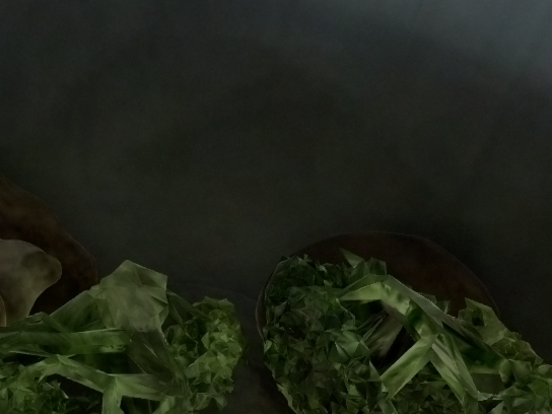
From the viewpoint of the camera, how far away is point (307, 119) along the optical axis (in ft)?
0.768

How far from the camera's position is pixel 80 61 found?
211 mm

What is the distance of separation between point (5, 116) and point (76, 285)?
46 mm

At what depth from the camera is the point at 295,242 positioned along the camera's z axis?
0.828 ft

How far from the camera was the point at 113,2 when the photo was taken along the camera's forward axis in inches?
8.07

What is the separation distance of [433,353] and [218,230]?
0.108 metres

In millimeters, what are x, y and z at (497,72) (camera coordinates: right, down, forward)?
(51, -31, 213)

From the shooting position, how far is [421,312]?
16.1 centimetres

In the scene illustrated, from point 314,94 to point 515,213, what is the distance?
0.189 ft

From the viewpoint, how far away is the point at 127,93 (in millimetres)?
222

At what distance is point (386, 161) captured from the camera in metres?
0.236

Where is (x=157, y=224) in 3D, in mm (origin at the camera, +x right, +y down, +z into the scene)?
(-32, 5, 246)

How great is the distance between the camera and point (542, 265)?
223mm

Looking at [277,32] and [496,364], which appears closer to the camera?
[496,364]

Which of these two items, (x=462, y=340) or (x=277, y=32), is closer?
(x=462, y=340)

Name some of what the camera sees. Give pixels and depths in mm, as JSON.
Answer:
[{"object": "large broccoli floret", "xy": [325, 355], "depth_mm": 156}]

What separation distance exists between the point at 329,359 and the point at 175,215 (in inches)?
4.04
